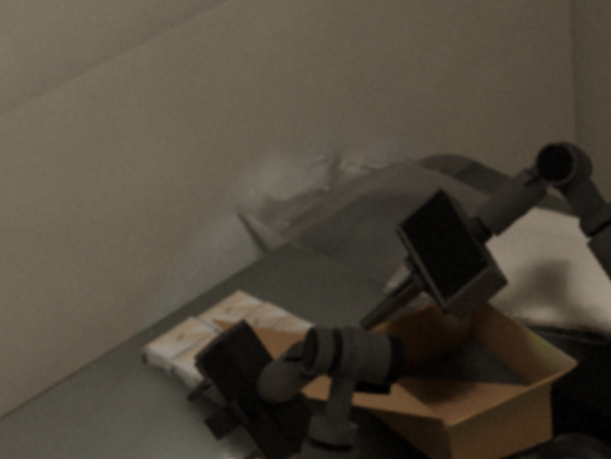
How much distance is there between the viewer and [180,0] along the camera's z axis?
2.89m

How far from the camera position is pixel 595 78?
3.62 meters

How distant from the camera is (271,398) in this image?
2.29 metres

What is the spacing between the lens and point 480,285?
8.321ft
